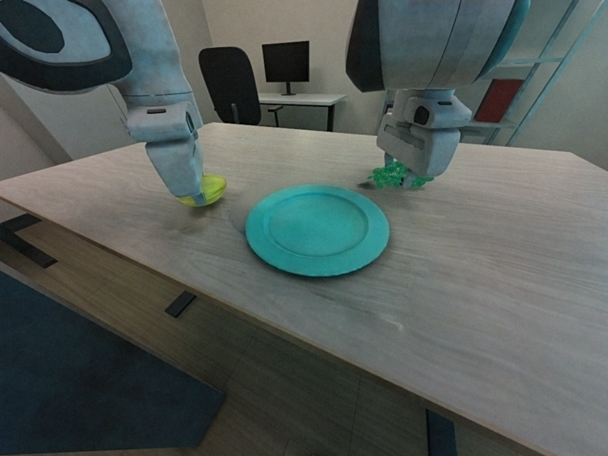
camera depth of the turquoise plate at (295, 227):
31.7cm
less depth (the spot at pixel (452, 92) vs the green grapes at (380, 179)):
the spot at pixel (452, 92)
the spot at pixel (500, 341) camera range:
18.7cm
